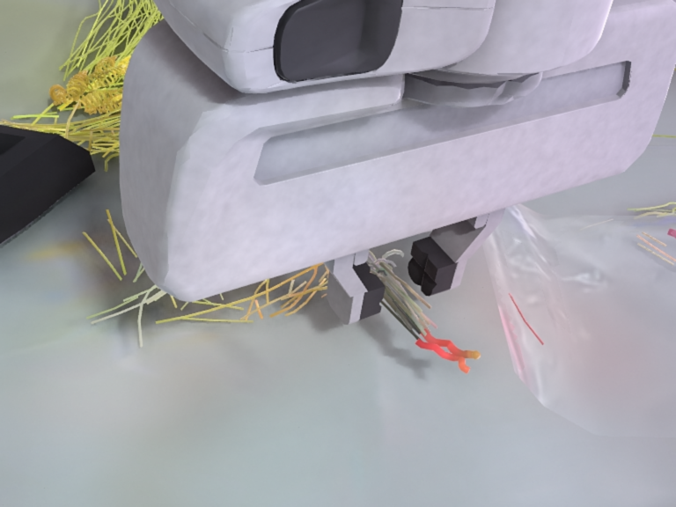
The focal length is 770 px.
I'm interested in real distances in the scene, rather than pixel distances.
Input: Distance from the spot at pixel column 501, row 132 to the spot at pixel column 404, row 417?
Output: As the crow flies, the spot at pixel column 404, row 417 to the spot at pixel column 501, row 132 is 0.114 m.
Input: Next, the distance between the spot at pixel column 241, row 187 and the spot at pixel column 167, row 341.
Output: The spot at pixel column 241, row 187 and the spot at pixel column 167, row 341 are 0.121 m apart.
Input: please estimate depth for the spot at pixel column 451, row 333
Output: In this image, the depth of the spot at pixel column 451, row 333 is roughly 0.328 m.
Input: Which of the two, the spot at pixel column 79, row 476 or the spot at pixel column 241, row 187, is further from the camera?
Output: Checking the spot at pixel column 79, row 476 against the spot at pixel column 241, row 187, the farther from the camera turns out to be the spot at pixel column 79, row 476.
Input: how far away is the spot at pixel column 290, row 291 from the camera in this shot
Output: The z-distance from the camera to the spot at pixel column 290, row 291 is 0.336 m.
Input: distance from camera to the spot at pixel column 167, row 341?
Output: The depth at the spot at pixel column 167, row 341 is 0.309 m.
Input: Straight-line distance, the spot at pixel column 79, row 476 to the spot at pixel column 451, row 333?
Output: A straight line from the spot at pixel column 79, row 476 to the spot at pixel column 451, row 333 would be 0.158 m long.
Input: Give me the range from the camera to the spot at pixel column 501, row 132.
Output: The distance between the lens and the spot at pixel column 501, row 132 is 0.250 m.
